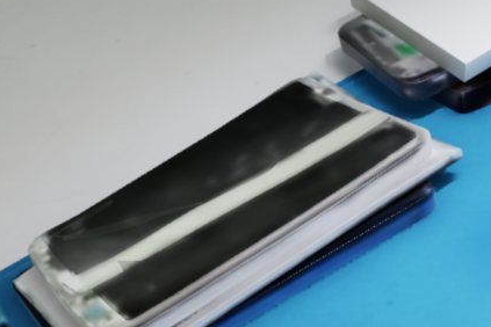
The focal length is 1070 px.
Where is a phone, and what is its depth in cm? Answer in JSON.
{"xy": [201, 220], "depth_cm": 44.2}
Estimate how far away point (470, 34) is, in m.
0.457
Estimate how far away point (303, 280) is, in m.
0.428
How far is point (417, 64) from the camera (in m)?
0.472
